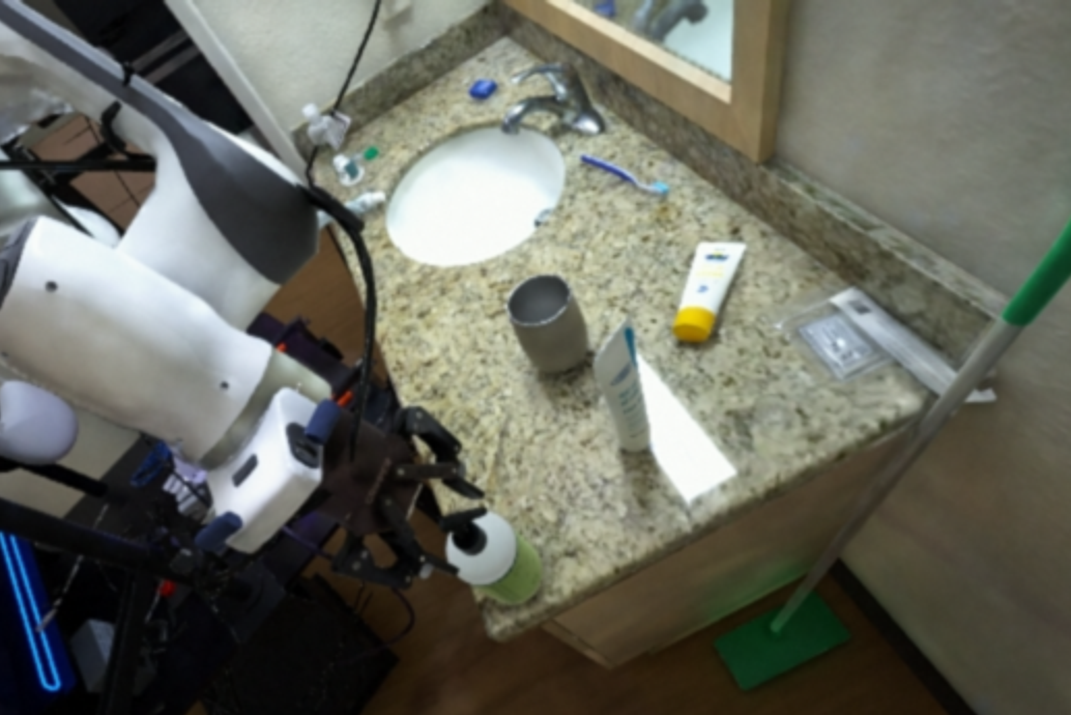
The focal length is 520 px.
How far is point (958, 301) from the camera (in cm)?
48.3
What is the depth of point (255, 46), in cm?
107.5
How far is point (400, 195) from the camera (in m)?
1.11
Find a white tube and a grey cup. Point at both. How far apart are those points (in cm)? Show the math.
White tube: at (709, 299), depth ≈ 63.0 cm
Grey cup: at (545, 301), depth ≈ 67.5 cm
Gap across the image ≈ 19.2 cm
Depth gap = 67.5 - 63.0 = 4.5 cm
Total distance = sqrt(gap across the image^2 + depth gap^2) = sqrt(19.2^2 + 4.5^2) = 19.7 cm
